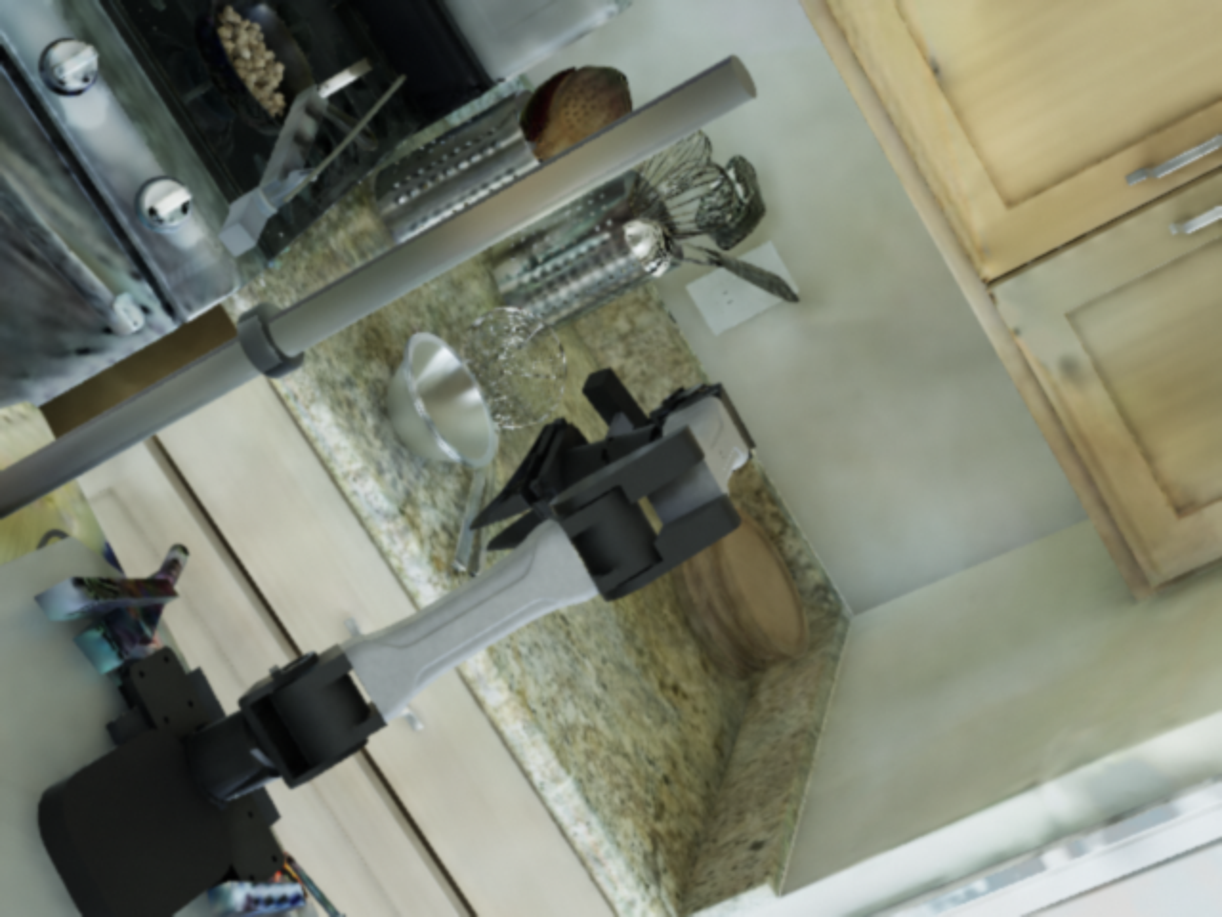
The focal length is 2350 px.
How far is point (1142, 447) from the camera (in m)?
2.34
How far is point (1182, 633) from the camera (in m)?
2.29
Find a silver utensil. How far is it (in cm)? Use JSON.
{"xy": [476, 491], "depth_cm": 228.3}
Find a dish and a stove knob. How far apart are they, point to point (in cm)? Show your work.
Dish: at (405, 404), depth ≈ 219.2 cm
Stove knob: at (167, 214), depth ≈ 201.0 cm
Gap across the image ≈ 24.5 cm
Depth gap = 219.2 − 201.0 = 18.2 cm
Straight-line distance = √(gap across the image² + depth gap²) = √(24.5² + 18.2²) = 30.5 cm
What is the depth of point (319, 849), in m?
2.33
